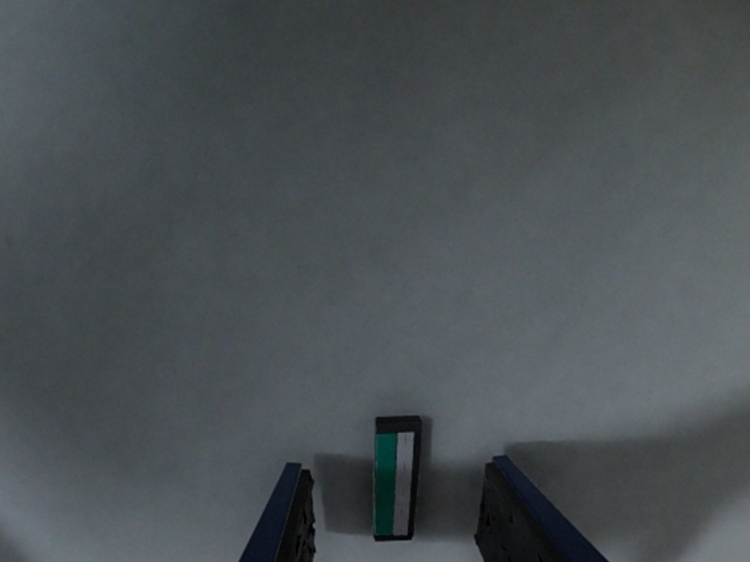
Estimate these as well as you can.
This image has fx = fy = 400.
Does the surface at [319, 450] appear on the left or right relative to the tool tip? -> left
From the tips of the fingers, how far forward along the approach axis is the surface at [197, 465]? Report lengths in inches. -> 0.3
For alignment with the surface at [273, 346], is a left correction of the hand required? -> yes
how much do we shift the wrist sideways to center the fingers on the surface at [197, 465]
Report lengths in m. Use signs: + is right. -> -0.052
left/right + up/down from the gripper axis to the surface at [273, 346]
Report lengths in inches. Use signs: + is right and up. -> [-1.1, 1.6]
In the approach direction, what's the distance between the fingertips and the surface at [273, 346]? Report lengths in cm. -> 0.5
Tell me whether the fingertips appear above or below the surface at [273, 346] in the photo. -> below
